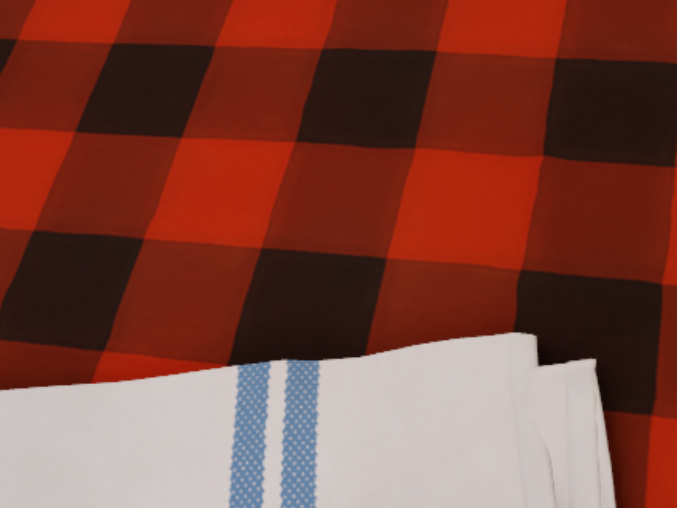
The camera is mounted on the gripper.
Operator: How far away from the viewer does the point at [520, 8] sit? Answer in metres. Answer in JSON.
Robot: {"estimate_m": 0.30}
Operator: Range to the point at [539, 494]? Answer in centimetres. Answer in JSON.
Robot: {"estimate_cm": 20}
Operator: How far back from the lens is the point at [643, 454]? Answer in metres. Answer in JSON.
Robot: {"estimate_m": 0.21}
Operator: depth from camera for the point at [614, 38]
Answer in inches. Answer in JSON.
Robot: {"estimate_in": 11}
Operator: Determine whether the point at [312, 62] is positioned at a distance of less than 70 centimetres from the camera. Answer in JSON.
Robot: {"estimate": true}
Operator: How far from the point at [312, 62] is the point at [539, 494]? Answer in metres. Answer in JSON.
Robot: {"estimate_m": 0.17}
